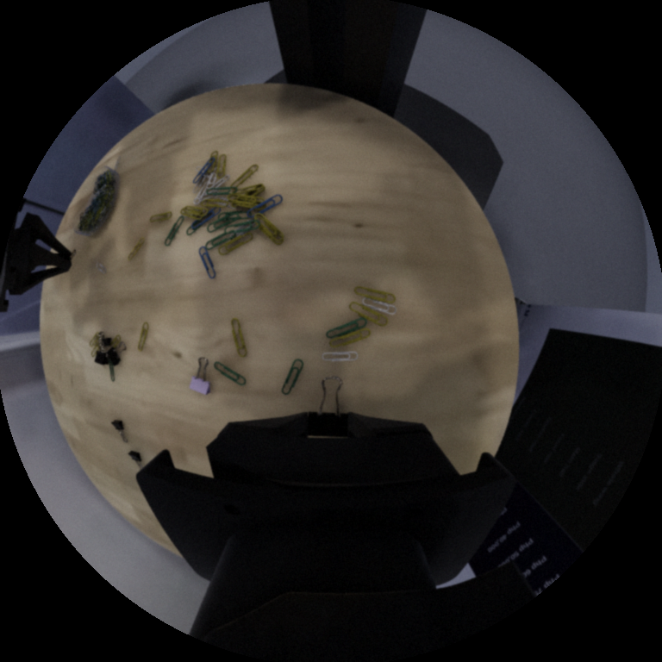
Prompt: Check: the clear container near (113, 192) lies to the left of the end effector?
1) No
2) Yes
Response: 2

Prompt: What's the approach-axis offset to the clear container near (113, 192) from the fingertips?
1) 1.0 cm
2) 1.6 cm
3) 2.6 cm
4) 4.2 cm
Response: 4

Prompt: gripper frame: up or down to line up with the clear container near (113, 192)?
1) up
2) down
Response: 1

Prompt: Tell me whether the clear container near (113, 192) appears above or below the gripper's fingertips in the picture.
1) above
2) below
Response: 1

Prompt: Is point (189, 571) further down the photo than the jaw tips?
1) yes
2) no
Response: 1

